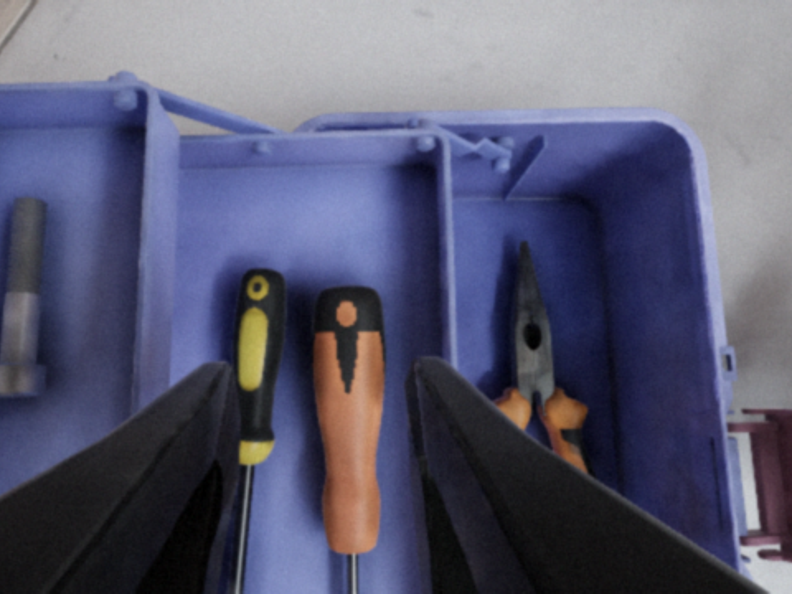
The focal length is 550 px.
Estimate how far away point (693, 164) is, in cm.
19.5
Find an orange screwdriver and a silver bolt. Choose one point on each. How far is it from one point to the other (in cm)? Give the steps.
Orange screwdriver: pixel (353, 490), depth ~ 16.3 cm
Silver bolt: pixel (17, 375), depth ~ 14.4 cm
Gap across the image ~ 9.6 cm
Depth gap = 16.3 - 14.4 = 1.9 cm
Total distance = sqrt(gap across the image**2 + depth gap**2) = sqrt(9.6**2 + 1.9**2) = 9.8 cm
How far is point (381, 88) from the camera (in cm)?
28.3
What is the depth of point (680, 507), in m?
0.20
